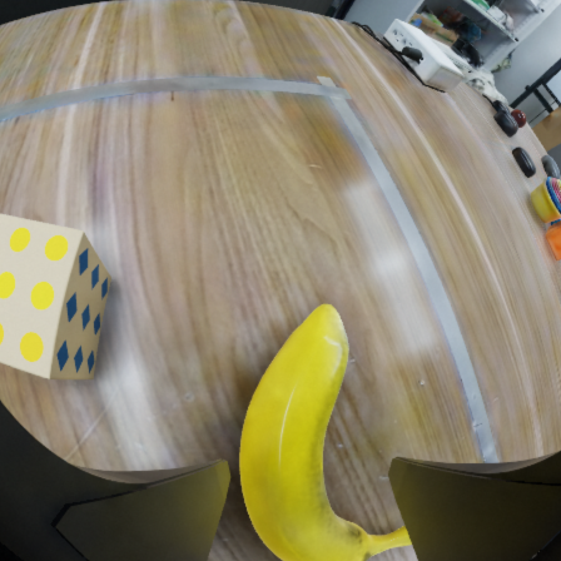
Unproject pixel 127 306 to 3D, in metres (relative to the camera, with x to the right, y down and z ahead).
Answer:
(-0.081, 0.014, 0.146)

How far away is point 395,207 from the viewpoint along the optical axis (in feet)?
0.75

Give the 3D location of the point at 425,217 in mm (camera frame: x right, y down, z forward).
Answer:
(127, -55, 239)

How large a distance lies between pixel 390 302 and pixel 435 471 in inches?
5.61

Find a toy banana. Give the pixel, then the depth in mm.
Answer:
(268, 452), 115 mm

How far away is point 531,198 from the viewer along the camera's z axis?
0.44 meters

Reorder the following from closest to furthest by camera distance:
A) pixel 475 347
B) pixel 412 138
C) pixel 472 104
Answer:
pixel 475 347
pixel 412 138
pixel 472 104

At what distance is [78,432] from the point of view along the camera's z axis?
0.382 feet

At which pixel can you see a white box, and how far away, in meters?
[441,74], 0.322 meters

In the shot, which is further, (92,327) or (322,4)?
(322,4)

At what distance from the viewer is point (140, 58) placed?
0.20 m

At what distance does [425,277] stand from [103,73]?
0.32 meters

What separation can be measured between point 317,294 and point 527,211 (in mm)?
520

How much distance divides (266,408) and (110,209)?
140 millimetres

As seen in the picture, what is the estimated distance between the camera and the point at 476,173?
305 millimetres

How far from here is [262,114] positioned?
21.7cm

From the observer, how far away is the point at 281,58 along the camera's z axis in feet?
0.84

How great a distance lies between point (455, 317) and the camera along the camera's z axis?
0.704ft

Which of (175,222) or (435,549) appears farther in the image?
(175,222)
